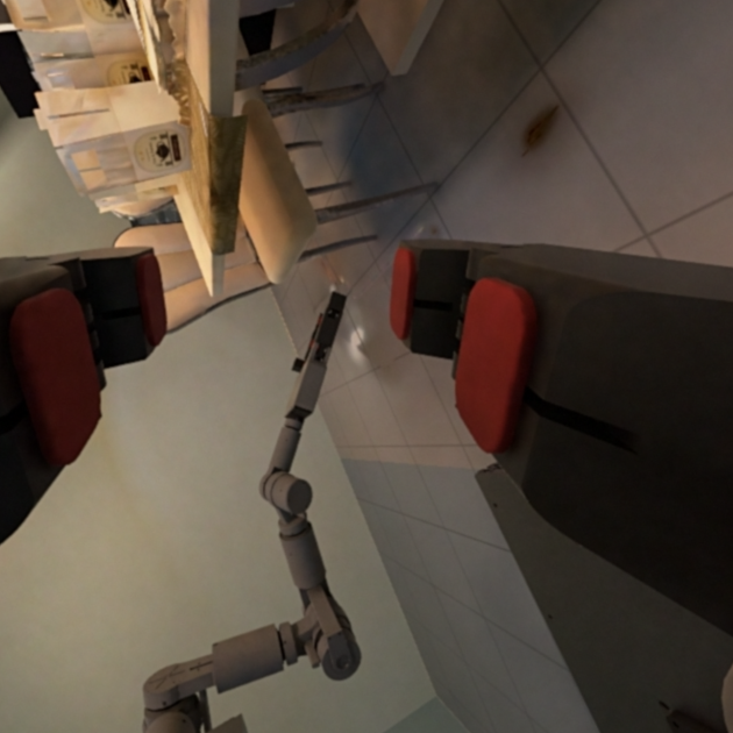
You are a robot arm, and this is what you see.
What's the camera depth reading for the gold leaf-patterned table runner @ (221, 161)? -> 48.6 cm
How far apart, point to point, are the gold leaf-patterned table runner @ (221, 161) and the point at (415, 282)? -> 51.1 cm
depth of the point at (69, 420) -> 6.0 cm
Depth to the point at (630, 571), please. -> 6.7 cm
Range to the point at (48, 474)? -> 5.6 cm
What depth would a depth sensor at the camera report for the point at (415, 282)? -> 13.5 cm
